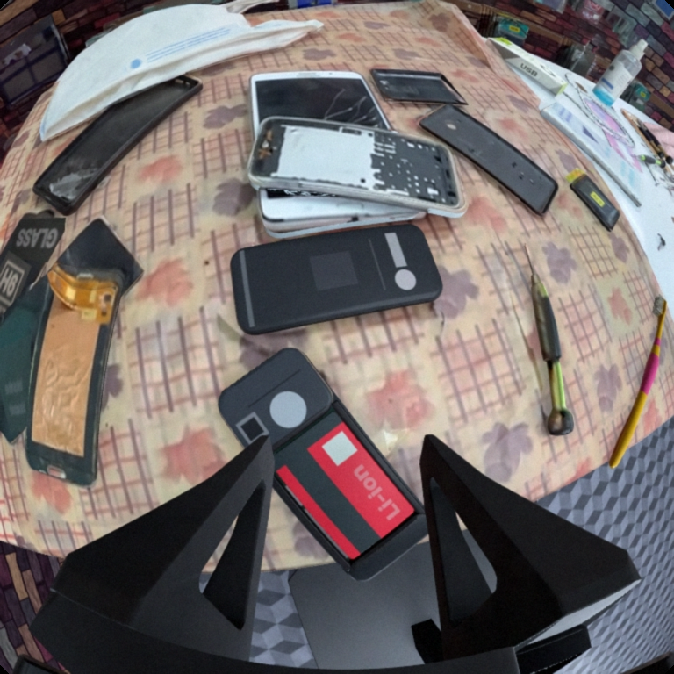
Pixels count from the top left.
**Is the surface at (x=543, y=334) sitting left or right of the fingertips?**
Right.

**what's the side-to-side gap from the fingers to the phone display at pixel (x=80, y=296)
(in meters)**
Left by 0.165 m.

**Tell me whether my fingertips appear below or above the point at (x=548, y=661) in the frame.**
Above.

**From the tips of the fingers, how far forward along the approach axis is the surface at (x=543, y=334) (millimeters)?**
Roughly 84 mm.

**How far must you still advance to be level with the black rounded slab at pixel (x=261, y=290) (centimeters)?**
Roughly 8.4 cm.

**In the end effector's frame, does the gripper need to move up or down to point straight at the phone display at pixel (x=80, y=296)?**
Up.

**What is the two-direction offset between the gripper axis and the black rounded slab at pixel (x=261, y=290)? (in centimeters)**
Left by 4.6 cm / up by 3.0 cm.

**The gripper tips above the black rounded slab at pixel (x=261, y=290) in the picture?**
No.

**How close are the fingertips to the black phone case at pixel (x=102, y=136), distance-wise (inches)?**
Roughly 13.0 in.

